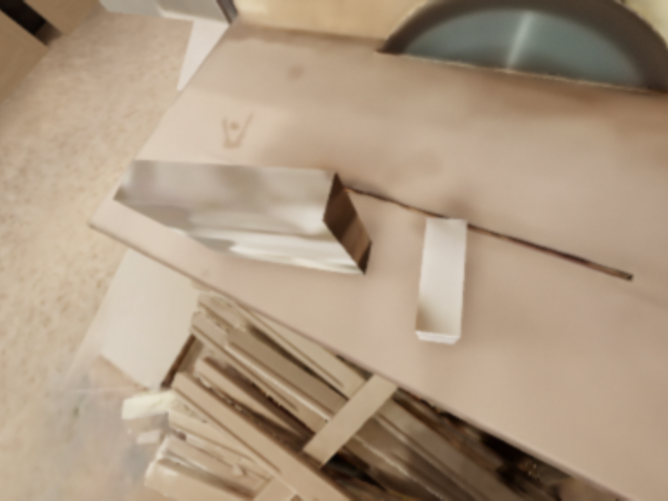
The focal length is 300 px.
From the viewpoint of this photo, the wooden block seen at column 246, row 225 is 5.8 inches away.
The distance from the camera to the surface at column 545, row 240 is 6.4 inches.
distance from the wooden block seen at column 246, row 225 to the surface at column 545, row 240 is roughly 6.5 inches
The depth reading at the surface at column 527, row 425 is 5.4 inches.
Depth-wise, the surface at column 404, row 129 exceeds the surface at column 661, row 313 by 3.4 inches.
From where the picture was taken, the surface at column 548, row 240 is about 6.4 inches away.
